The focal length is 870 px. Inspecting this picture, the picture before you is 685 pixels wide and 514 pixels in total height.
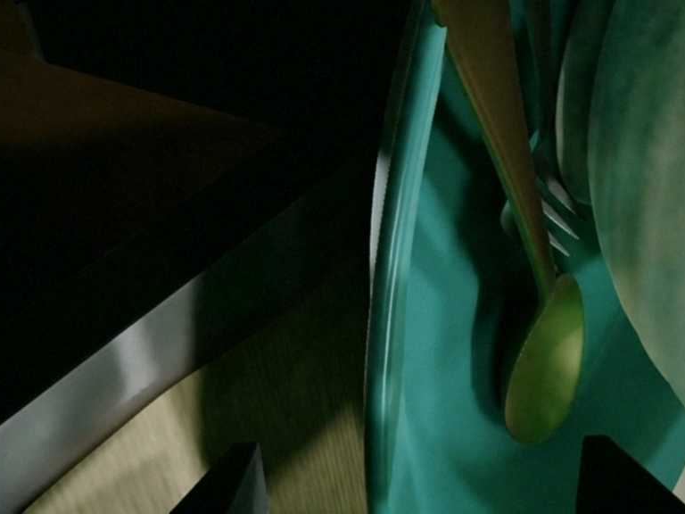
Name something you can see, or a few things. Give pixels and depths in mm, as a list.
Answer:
- fork [540,19]: 118 mm

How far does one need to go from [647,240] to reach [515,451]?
0.092m

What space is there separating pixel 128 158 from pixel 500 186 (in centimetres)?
30.8

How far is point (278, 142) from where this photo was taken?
154 millimetres

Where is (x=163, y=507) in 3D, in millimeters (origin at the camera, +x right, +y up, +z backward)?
(-27, -38, -131)

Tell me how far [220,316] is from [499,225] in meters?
0.072

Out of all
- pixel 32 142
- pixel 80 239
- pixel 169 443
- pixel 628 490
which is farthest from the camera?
pixel 32 142

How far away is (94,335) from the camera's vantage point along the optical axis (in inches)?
4.59

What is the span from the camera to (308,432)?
0.157m

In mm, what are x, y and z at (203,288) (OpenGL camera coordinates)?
(-20, -5, -127)

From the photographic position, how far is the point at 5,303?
35.1 cm

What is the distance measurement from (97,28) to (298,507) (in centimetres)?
77.2

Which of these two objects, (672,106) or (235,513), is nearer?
(235,513)

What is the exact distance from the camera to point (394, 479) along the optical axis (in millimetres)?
114

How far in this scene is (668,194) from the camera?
5.42 inches

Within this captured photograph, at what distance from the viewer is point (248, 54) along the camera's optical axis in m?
0.732

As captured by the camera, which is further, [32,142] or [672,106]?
[32,142]

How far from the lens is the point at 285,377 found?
0.482ft
